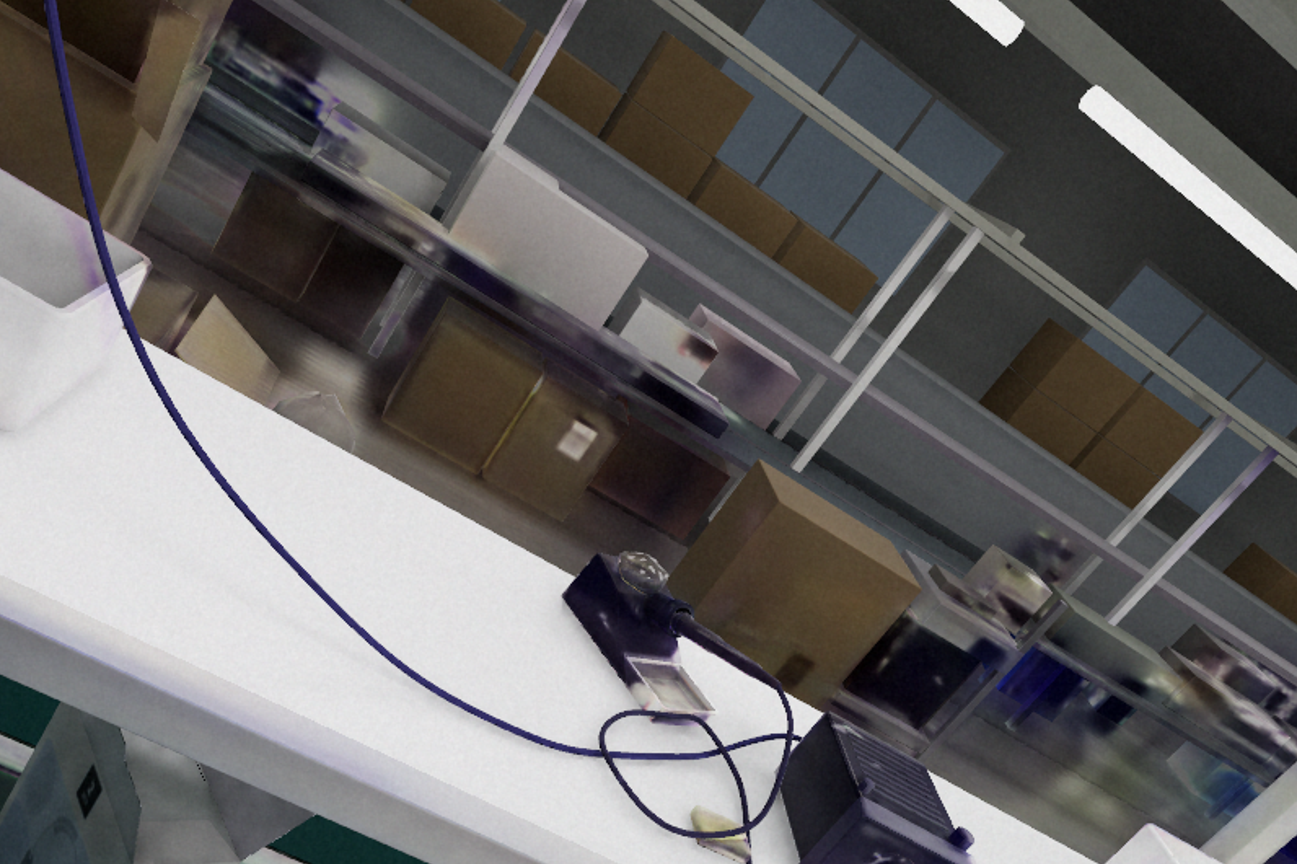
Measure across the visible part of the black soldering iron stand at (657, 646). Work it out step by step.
Physical span ≈ 16.9 cm
Endpoints: (593, 556), (711, 720)
Apparent span = √((711 − 593)² + (720 − 556)²) = 202 px
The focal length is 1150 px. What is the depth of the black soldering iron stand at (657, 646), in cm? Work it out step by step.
Depth = focal length × physical span / apparent span = 1150 × 16.9 / 202 = 96.2 cm
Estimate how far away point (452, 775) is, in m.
0.711
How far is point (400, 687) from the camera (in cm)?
74.8
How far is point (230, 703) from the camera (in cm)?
65.8
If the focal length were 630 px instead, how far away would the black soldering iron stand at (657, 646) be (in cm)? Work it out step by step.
Depth = focal length × physical span / apparent span = 630 × 16.9 / 202 = 52.7 cm
